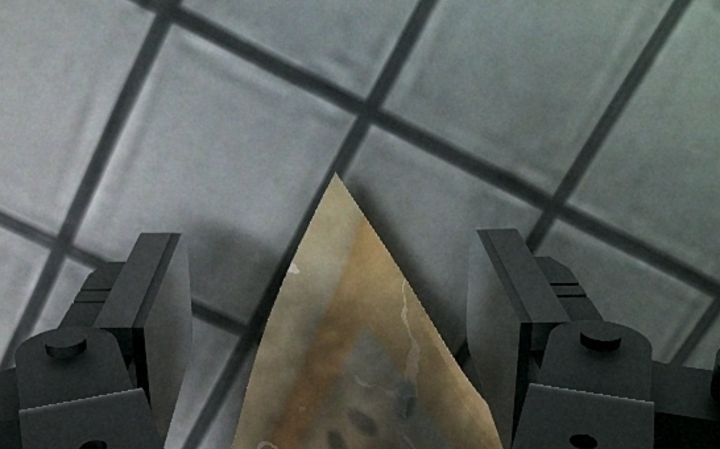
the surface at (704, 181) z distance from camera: 17.2 centimetres.
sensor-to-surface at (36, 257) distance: 17.1 centimetres.
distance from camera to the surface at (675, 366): 11.9 centimetres.
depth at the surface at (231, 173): 16.8 centimetres.
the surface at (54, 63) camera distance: 16.0 centimetres.
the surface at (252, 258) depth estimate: 17.3 centimetres.
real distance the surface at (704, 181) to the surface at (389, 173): 5.7 centimetres.
